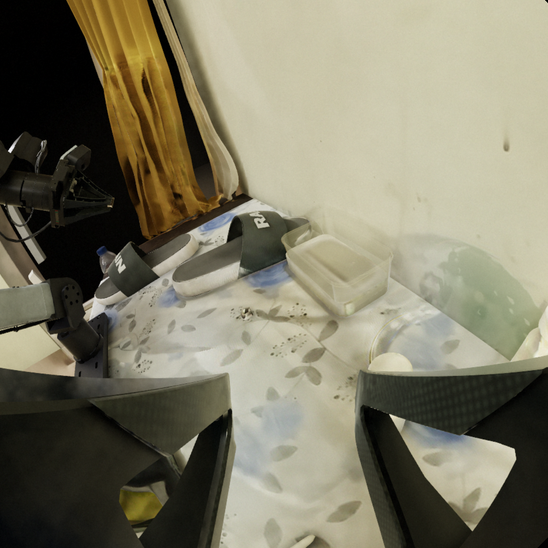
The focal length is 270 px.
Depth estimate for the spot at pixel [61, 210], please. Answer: 0.305 m
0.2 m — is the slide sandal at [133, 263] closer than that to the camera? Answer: No
